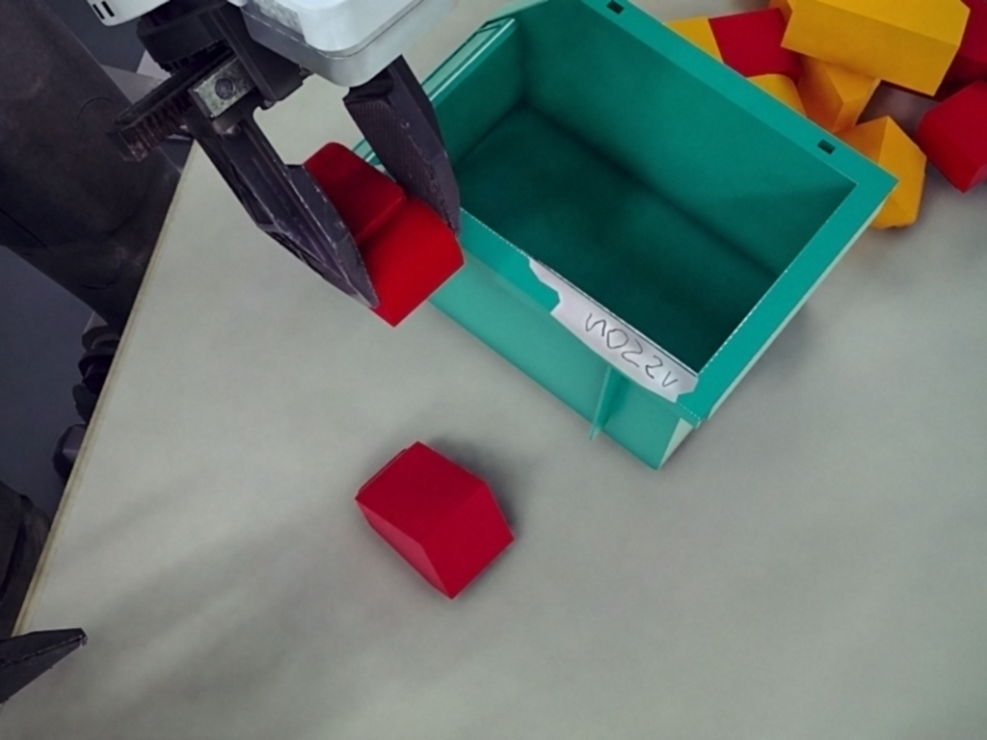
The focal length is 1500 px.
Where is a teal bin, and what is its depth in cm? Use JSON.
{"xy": [595, 146], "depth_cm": 61.0}
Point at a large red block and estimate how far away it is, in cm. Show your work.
Location: (436, 530)
Opposite edges: (387, 463), (488, 564)
Apparent size = sqrt((488 - 387)**2 + (564 - 463)**2) = 143 px
Actual size ~ 5.1 cm
Depth = focal length * actual size / apparent size = 1500 * 5.1 / 143 = 53.5 cm
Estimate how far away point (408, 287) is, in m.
0.452
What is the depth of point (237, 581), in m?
0.527
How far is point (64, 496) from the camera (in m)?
0.538
